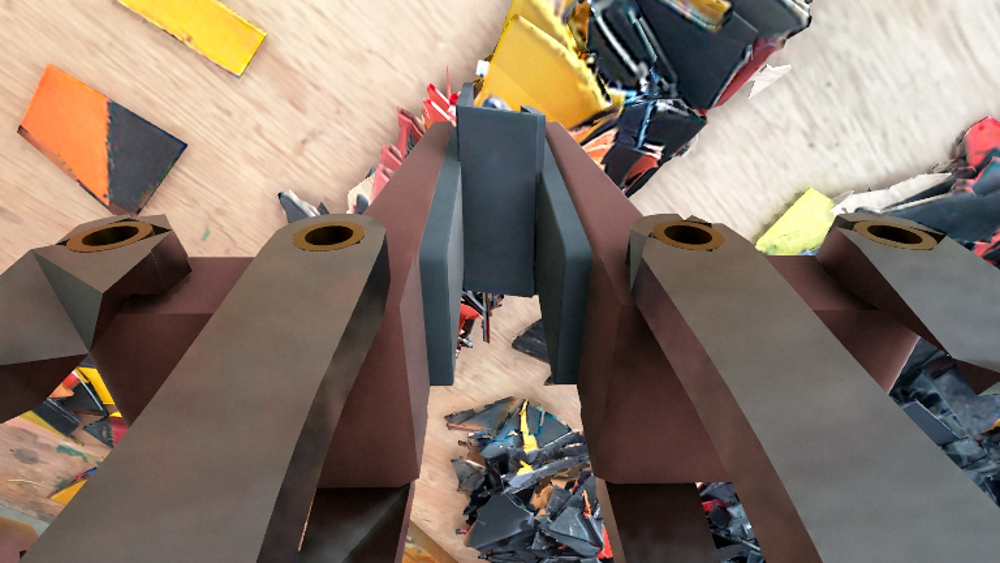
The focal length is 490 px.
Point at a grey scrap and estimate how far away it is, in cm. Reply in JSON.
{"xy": [503, 158], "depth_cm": 7.7}
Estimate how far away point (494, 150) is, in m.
0.077
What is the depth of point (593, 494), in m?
0.318
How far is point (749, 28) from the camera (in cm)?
15.7
